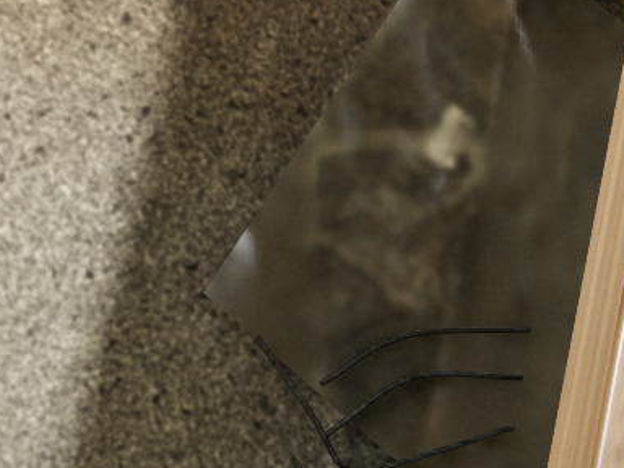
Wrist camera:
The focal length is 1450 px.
Estimate the distance that separates the spot at <216, 221> and the spot at <312, 402>. I need it in metres.
0.17 m

Estimate how far the spot at <203, 171> lies from the spot at <385, 164> in the physical scene. I need it in metres.
0.16 m

How far does the camera sit from the spot at <493, 314>, in metres?
1.29 m

Tell me the distance from the viewpoint to the spot at <507, 4>. I need it in metres.
1.35 m

How far does the camera sit from the spot at <221, 212>, in metres?
1.23 m

